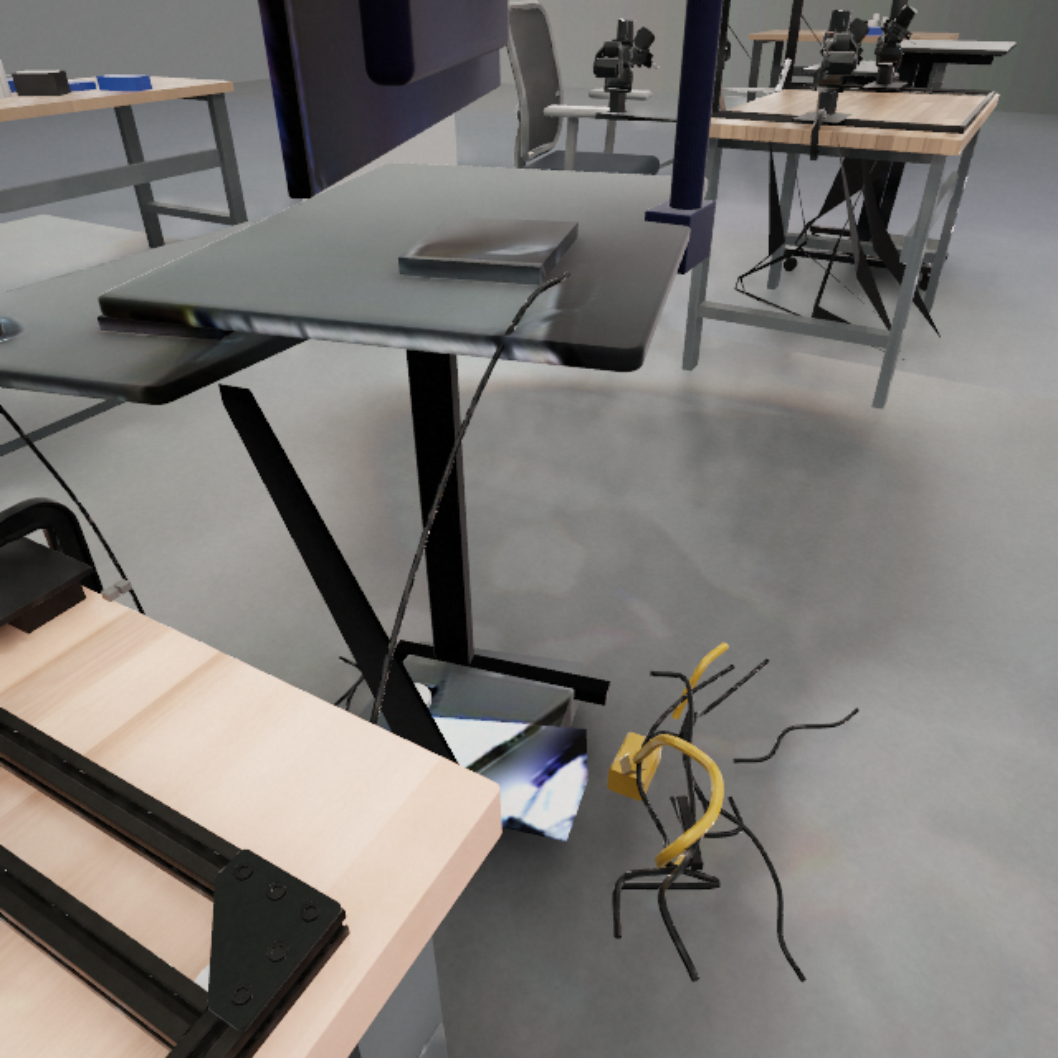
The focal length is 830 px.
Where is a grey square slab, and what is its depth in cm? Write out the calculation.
Position in the image: (438, 252)
Opposite edges: (413, 245), (564, 254)
Apparent size = √((564 − 413)² + (254 − 245)²) = 151 px
Physical size ≈ 13.6 cm
Depth = focal length × physical size / apparent size = 830 × 13.6 / 151 = 74.8 cm
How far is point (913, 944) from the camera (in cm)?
120.9
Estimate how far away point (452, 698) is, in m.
1.487
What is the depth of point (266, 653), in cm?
173.4
